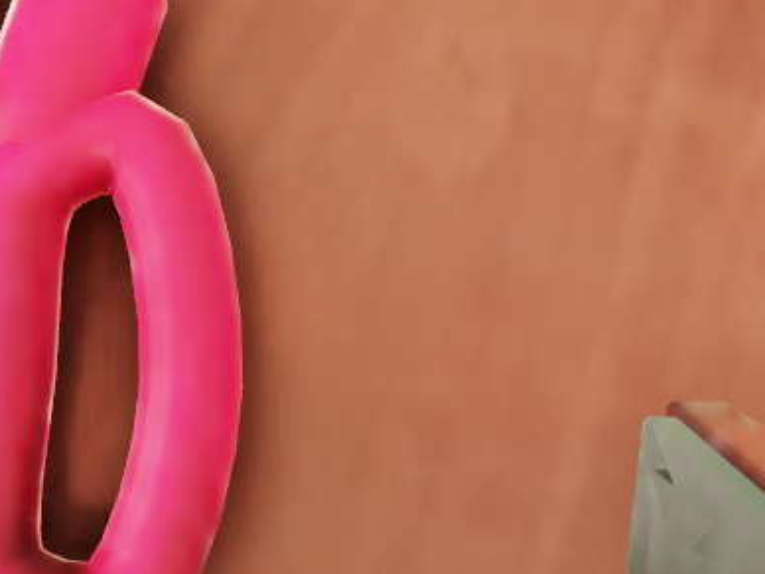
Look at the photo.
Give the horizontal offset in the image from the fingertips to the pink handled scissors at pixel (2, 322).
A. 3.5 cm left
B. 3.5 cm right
A
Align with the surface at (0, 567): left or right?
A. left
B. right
A
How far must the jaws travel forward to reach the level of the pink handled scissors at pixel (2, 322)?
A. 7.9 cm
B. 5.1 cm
B
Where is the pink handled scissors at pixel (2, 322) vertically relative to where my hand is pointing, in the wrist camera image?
0.7 cm up
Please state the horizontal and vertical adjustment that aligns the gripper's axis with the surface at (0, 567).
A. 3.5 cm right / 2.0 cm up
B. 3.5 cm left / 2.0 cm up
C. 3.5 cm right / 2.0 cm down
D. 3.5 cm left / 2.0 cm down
D
